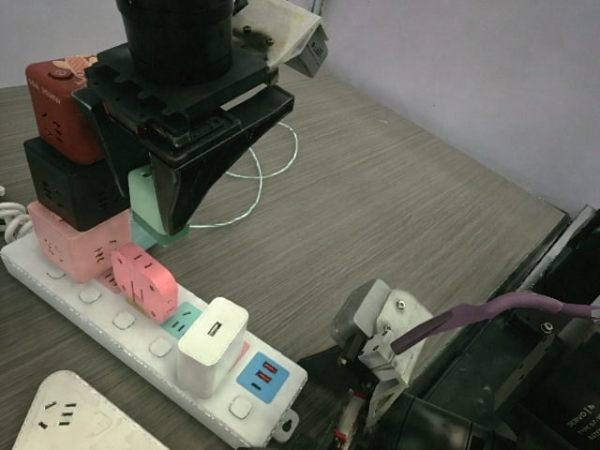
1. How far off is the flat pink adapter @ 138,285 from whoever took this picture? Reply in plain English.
It's roughly 13.2 inches from the lens.
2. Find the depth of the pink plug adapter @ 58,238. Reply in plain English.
Close to 13.2 inches.
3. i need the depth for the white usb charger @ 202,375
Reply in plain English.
That's 11.3 inches.
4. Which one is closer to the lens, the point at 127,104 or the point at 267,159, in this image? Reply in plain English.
The point at 127,104, I think.
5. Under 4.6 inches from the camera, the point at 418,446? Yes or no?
No.
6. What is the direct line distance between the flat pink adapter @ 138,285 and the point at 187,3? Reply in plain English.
Roughly 9.0 inches.
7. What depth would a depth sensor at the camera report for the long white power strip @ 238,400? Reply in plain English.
Roughly 12.4 inches from the viewpoint.
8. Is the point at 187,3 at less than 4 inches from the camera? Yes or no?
No.
